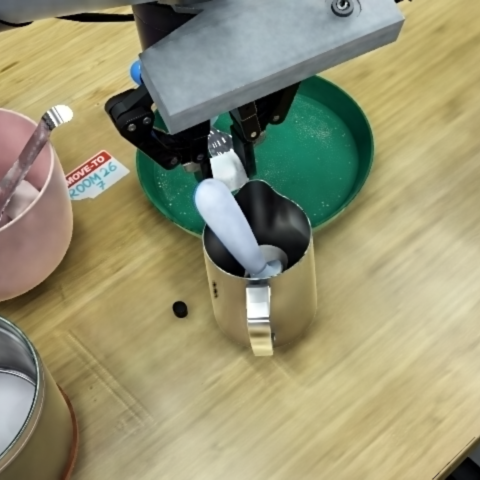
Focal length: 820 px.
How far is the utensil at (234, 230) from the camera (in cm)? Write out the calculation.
Physical span ~ 2.1 cm
Edge pixels: (220, 241), (247, 222)
Apparent span = sqrt((247 - 220)**2 + (241 - 222)**2) = 33 px
Distance = focal length * physical span / apparent span = 820 * 2.1 / 33 = 52.2 cm
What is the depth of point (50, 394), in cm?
46.6
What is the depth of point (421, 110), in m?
0.679
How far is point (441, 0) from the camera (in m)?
0.762
